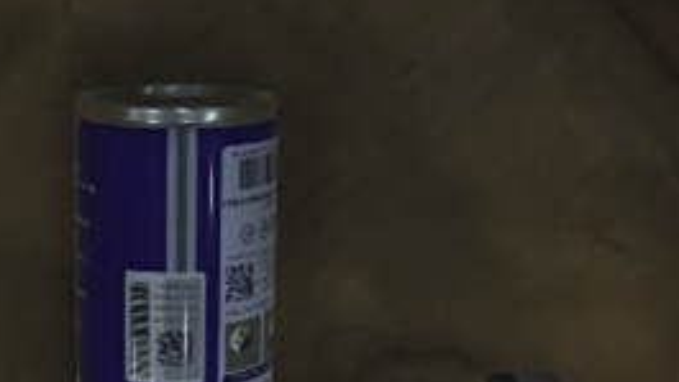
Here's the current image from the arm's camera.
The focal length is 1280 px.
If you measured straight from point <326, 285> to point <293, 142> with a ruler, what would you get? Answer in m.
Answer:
Approx. 0.037 m.
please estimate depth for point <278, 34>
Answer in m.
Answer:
Approx. 0.303 m.
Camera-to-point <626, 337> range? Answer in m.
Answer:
Approx. 0.330 m.
